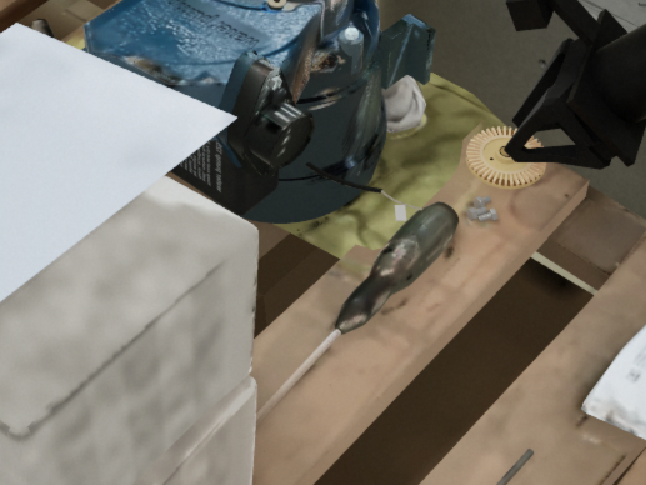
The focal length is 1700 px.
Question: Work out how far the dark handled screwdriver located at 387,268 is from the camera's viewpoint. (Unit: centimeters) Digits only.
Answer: 115.3

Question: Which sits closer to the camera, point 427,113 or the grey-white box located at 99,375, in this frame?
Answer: grey-white box located at 99,375

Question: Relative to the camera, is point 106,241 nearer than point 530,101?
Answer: yes

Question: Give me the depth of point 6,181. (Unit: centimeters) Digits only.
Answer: 88.0

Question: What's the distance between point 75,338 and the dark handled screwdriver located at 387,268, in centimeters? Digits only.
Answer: 37.5

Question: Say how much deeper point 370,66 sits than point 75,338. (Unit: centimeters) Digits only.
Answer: 34.4

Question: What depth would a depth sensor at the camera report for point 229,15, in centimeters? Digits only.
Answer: 108.4

